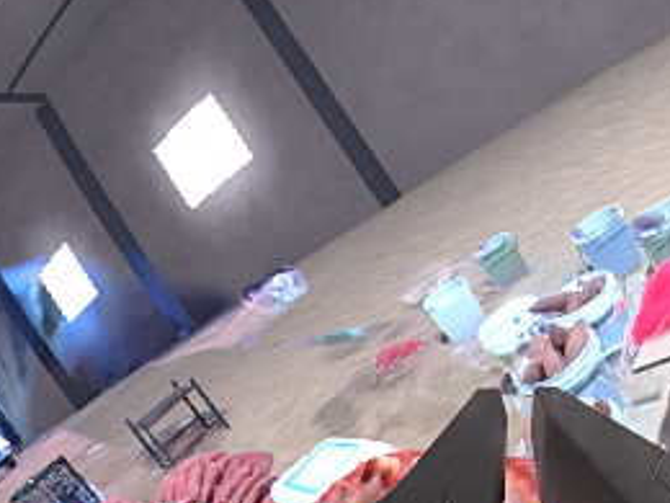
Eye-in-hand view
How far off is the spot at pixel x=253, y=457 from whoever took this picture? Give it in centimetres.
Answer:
That's 193.4 cm.
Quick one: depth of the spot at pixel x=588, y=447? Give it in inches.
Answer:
It's about 2.8 in away.
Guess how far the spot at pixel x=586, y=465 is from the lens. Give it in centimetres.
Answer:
Estimated at 6.9 cm.
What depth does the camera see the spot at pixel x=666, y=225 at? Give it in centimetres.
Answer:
Roughly 148.8 cm from the viewpoint.
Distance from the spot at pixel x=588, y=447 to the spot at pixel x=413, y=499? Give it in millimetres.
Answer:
~25 mm
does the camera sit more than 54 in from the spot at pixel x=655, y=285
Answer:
no
